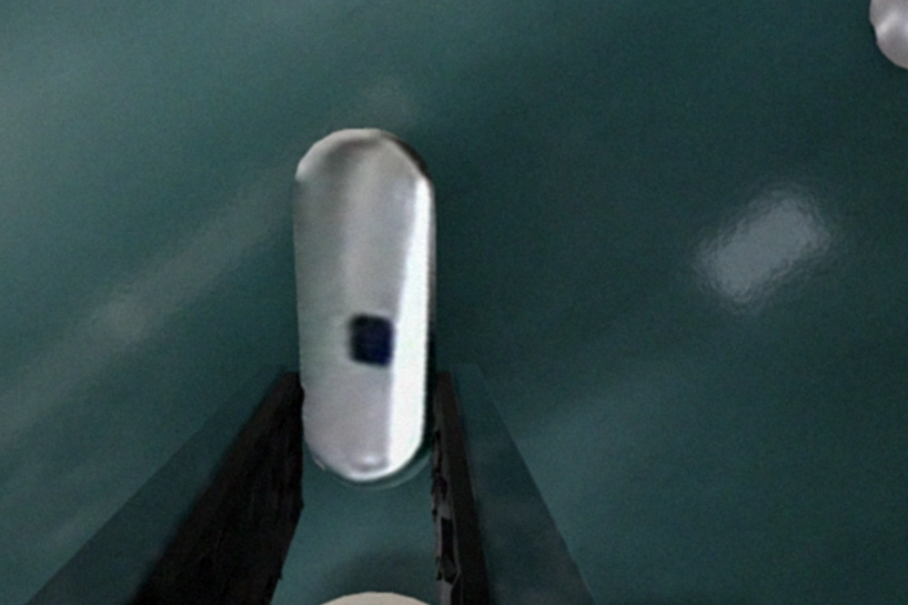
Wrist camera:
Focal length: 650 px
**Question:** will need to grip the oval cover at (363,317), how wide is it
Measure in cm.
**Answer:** My estimate is 2.0 cm.

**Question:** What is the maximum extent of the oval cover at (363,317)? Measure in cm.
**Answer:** Around 5.3 cm, longest side.

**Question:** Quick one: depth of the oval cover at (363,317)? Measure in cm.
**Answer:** 9.0 cm from the camera.

